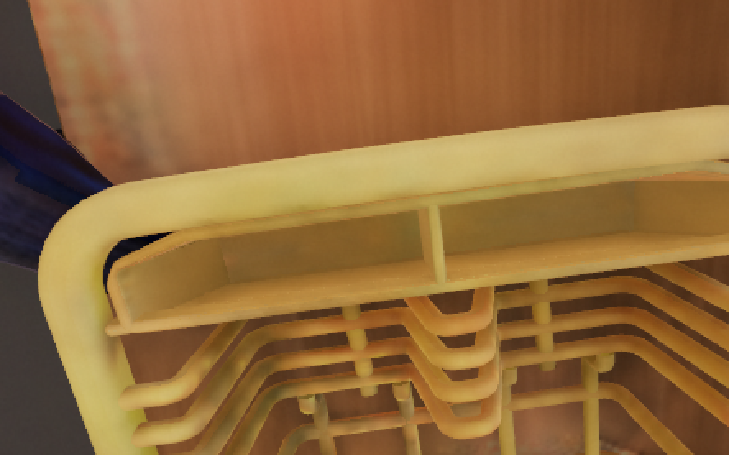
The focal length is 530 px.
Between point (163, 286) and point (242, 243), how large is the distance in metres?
0.028

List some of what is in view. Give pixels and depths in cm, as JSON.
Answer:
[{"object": "yellow dish rack", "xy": [394, 247], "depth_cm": 12.6}]

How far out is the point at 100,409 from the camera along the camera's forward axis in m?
0.093

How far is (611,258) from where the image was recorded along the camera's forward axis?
0.280 ft

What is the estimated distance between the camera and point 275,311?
89 mm

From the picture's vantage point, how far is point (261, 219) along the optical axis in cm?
8.5

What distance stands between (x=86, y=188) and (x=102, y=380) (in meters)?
0.041

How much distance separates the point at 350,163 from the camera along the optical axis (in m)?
0.082

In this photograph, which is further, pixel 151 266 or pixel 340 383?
pixel 340 383

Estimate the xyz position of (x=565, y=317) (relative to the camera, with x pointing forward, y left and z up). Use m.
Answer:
(0.129, -0.051, -0.023)

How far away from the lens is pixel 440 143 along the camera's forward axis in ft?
0.267

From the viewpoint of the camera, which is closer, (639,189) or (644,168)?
(644,168)

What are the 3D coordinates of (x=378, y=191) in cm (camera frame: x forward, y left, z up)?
(8.2, -0.2, 0.5)

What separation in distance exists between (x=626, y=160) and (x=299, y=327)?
84 millimetres

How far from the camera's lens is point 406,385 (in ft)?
0.442

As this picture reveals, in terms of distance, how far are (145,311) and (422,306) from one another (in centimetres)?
5.2

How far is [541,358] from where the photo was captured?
131 millimetres

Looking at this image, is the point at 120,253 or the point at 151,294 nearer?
the point at 151,294
